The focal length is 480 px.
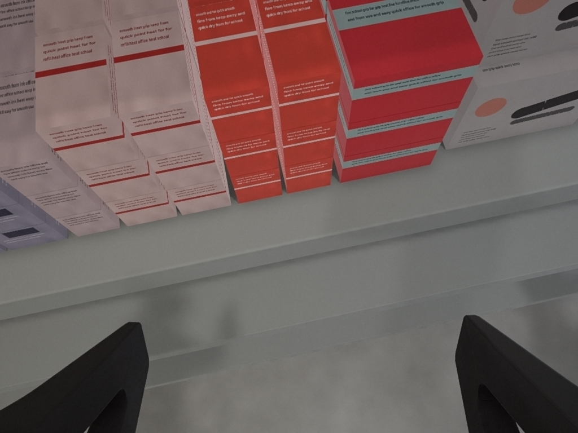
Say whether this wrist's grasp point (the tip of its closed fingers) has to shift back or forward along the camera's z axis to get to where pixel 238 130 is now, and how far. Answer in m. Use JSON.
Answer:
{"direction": "forward", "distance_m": 0.166}

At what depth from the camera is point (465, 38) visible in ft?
0.877

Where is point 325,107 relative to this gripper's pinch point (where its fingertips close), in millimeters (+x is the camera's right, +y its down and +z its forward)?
(19, -91, 164)

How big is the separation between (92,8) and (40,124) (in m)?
0.078

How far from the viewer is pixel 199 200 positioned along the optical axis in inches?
13.85

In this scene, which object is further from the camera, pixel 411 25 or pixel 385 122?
pixel 385 122

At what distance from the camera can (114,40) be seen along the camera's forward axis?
26.3 centimetres

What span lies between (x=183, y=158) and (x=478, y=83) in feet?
0.634

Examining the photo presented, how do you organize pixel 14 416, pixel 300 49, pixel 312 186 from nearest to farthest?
pixel 14 416
pixel 300 49
pixel 312 186

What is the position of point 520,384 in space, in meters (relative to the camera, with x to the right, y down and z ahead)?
(0.039, 0.028, 0.081)

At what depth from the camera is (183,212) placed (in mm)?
364

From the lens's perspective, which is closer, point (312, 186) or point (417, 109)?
point (417, 109)

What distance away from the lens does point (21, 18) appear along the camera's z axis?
305 millimetres

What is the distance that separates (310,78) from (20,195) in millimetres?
200

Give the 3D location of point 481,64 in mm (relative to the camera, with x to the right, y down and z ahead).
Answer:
(125, -98, 312)

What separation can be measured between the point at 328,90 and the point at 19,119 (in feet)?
0.579

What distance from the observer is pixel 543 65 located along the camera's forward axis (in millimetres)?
315

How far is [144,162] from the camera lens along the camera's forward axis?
0.297 metres

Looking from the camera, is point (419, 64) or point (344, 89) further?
point (344, 89)

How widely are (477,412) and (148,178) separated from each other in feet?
0.832

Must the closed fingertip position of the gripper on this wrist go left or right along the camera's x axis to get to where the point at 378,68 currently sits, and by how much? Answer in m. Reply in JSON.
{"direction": "right", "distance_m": 0.046}

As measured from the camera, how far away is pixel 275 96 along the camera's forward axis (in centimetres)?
27.7

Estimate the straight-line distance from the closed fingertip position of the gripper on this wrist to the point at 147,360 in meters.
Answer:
0.037

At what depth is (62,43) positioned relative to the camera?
264mm

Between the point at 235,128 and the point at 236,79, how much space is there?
34mm

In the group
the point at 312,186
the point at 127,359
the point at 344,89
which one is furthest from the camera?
the point at 312,186

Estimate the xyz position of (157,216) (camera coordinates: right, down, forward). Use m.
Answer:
(-0.099, 0.000, 0.362)
